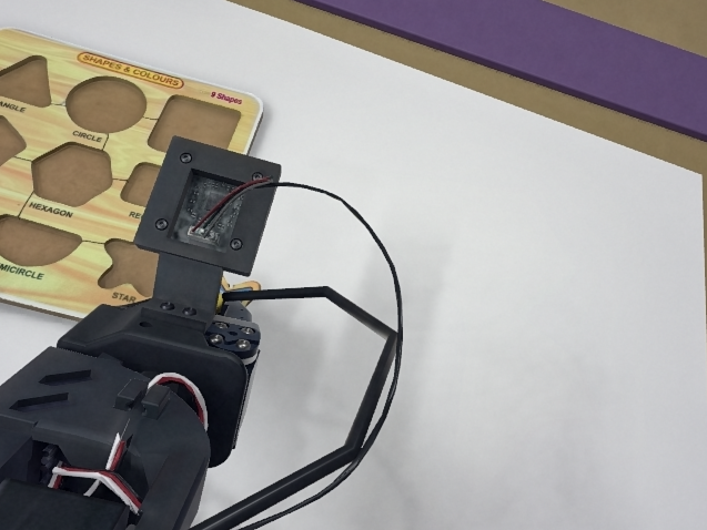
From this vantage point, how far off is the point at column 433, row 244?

Maybe 36.7 centimeters.

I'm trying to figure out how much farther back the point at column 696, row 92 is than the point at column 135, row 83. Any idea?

Around 13.9 centimeters deeper.

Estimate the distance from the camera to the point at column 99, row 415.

The camera is 15.6 centimeters from the point at column 99, row 415.

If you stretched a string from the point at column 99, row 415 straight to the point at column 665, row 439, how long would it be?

About 31.7 centimeters, straight-line.

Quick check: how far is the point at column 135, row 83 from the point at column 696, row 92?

Just about 48.4 centimeters.

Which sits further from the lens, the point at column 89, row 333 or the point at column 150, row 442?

That would be the point at column 89, row 333.

